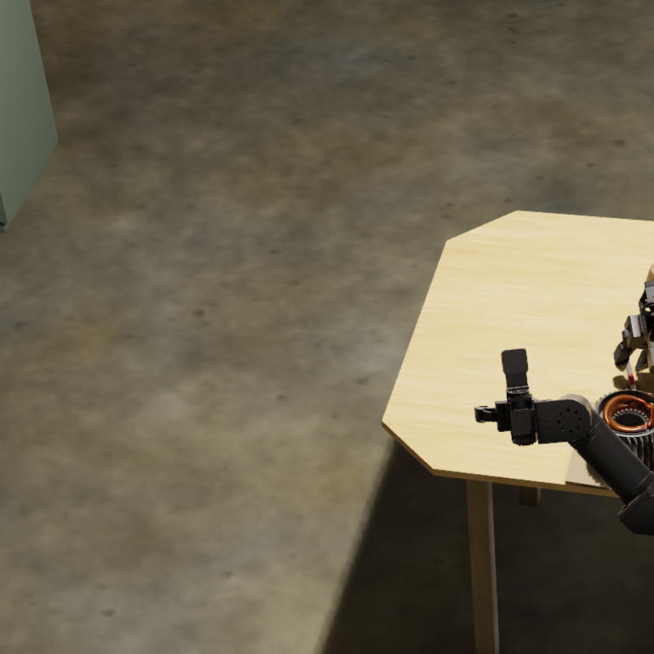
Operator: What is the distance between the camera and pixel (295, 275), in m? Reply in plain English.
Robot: The depth of pixel (295, 275) is 6.05 m.
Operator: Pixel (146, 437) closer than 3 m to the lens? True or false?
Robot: false
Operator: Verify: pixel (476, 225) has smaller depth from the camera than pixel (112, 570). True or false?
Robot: false
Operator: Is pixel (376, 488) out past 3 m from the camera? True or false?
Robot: true
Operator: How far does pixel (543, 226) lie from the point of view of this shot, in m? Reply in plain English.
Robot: Pixel (543, 226) sits 4.85 m from the camera.
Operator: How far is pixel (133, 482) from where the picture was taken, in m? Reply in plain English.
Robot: From the lens, pixel (133, 482) is about 5.40 m away.
